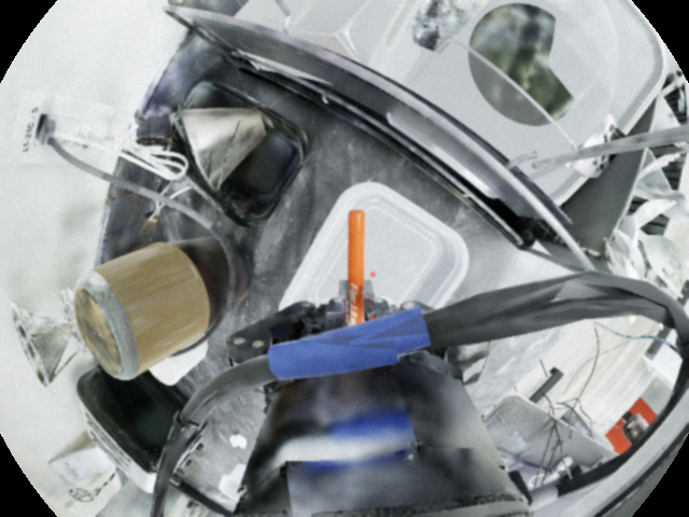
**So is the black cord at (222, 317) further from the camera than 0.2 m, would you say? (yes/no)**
yes

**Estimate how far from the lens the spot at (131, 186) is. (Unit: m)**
~0.156 m

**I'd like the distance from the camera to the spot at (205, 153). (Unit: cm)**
~21.6 cm

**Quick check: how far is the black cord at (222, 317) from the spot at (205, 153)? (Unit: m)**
~0.165 m

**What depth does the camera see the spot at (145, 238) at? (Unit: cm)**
~34.7 cm

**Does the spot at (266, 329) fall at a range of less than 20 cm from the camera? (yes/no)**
yes

